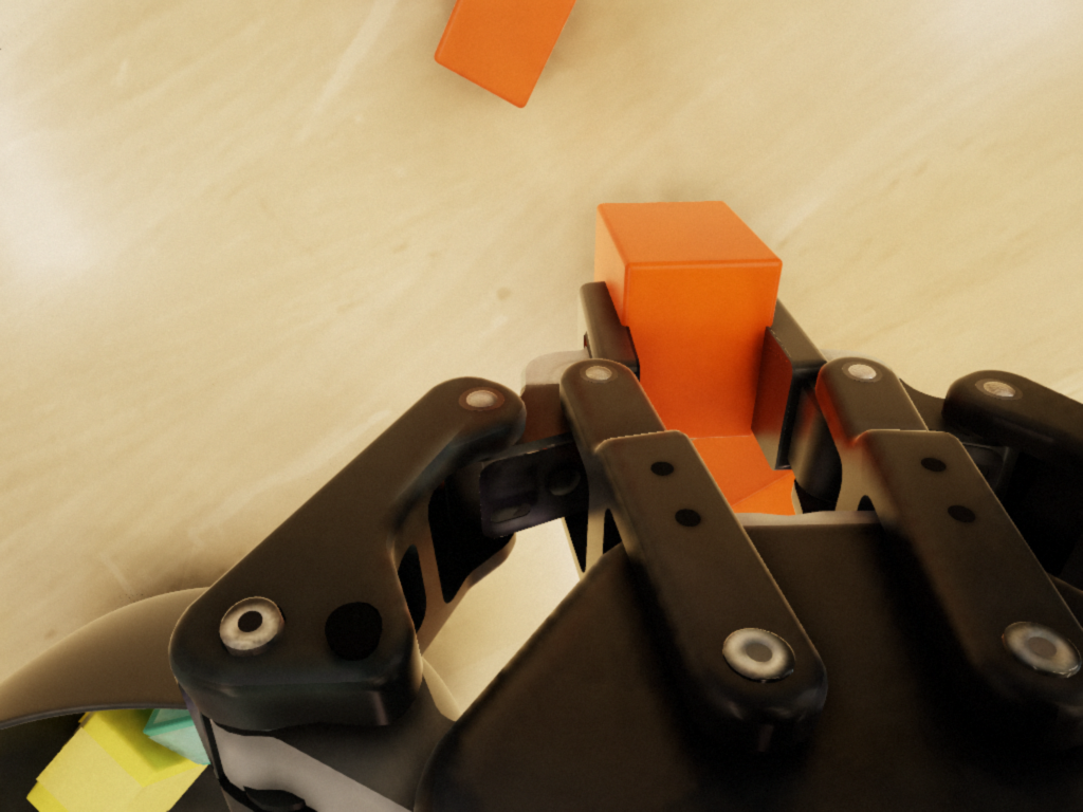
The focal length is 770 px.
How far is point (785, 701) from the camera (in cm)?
6.2
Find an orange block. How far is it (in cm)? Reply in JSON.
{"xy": [721, 288], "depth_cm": 13.3}
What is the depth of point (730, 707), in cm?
6.3
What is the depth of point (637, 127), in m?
0.177
